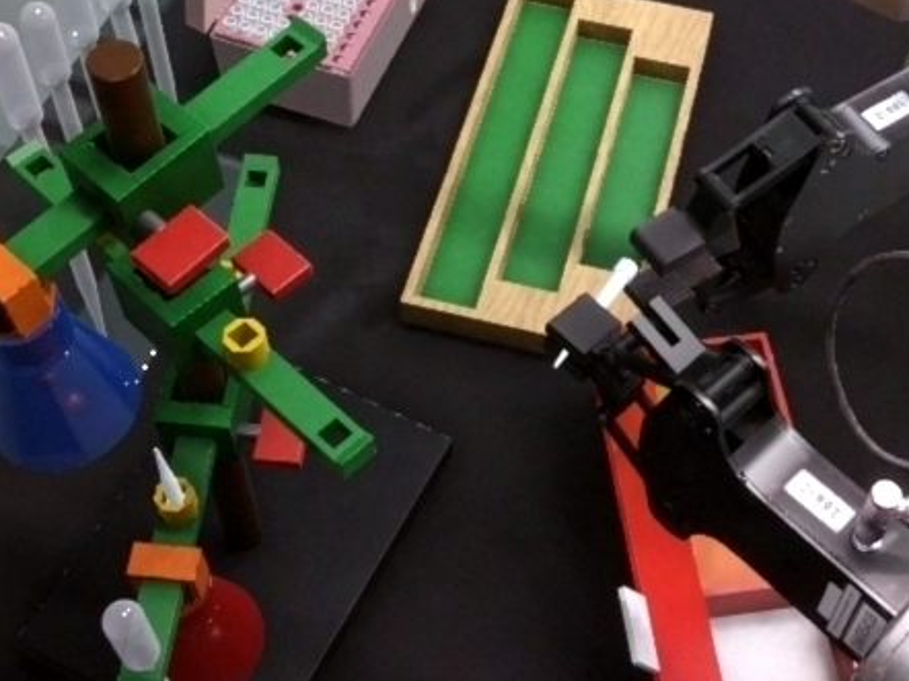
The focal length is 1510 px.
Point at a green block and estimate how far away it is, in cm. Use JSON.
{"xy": [99, 182], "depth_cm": 44.2}
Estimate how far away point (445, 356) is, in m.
0.749
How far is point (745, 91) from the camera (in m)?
0.861
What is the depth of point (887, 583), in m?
0.437
